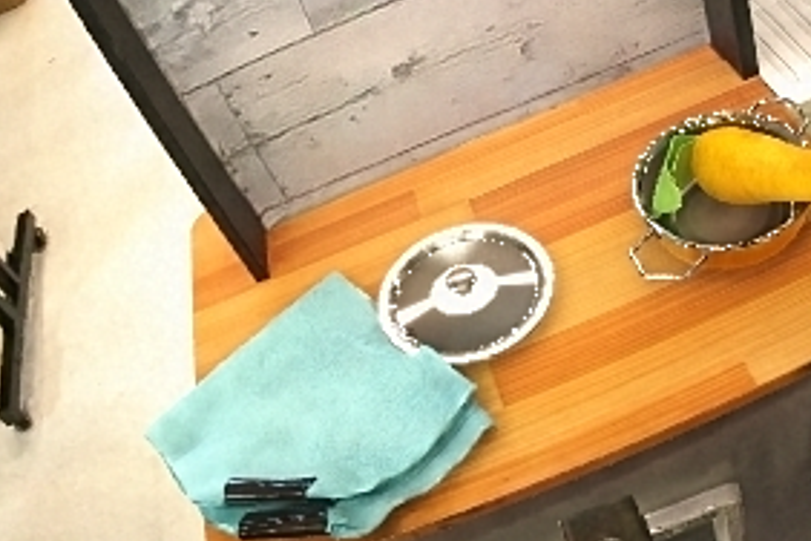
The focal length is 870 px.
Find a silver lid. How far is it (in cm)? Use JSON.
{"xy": [478, 271], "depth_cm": 48.1}
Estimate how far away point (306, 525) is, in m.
0.38
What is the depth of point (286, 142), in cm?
53.7
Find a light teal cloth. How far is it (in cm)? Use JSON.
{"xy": [277, 407], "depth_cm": 45.0}
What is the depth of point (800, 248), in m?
0.43
